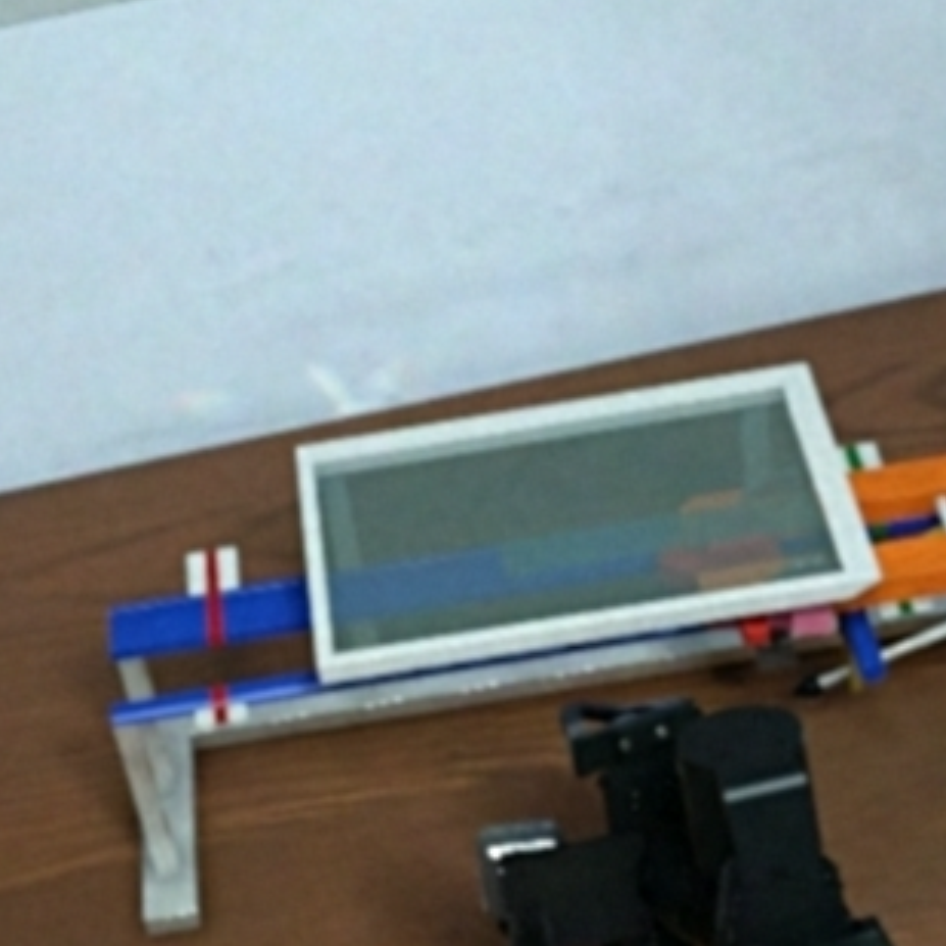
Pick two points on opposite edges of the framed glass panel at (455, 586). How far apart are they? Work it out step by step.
Real size ≈ 43.2 cm
Opposite edges: (119, 749), (820, 410)
Size in pixels = √((820 − 119)² + (749 − 410)²) = 779 px
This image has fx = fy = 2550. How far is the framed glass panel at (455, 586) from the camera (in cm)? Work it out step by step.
Depth = focal length × real size ÷ size in pixels = 2550 × 43.2 ÷ 779 = 141.4 cm
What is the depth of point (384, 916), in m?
1.449
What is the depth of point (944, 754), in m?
1.480
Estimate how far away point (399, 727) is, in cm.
155.9
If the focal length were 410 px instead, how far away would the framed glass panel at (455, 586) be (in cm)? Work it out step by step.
Depth = focal length × real size ÷ size in pixels = 410 × 43.2 ÷ 779 = 22.7 cm
